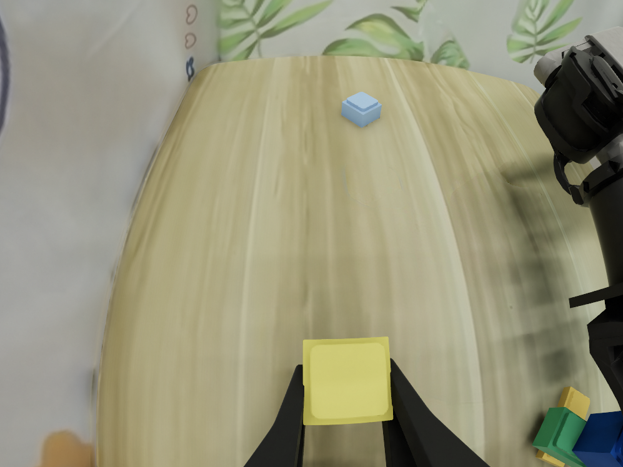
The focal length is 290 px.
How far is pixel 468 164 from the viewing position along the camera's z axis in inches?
10.71

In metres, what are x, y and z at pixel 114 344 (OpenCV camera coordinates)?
(-0.162, 0.090, 0.187)

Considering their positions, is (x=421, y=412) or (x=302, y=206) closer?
(x=421, y=412)

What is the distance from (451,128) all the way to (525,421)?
0.311 m

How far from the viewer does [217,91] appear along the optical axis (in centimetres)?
35.3

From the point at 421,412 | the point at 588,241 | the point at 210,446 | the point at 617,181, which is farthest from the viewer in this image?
the point at 588,241

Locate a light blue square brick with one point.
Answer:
(357, 107)

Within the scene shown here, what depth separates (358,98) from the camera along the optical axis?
11.48 inches

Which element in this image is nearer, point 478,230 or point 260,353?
point 260,353

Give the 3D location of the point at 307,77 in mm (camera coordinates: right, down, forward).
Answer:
(-6, -214, 359)

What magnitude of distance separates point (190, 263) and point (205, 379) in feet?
0.309

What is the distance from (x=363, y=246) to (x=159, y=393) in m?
0.195

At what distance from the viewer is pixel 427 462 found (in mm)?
54

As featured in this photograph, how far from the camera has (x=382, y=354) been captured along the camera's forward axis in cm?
9.3

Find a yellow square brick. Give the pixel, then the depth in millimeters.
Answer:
(338, 395), 86 millimeters

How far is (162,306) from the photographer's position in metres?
0.205

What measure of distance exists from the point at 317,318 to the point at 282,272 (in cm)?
4.5

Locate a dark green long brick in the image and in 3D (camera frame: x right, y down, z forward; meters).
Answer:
(557, 428), at (0.167, 0.133, 0.113)

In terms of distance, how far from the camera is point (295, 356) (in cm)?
18.6

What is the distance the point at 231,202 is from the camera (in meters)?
0.253
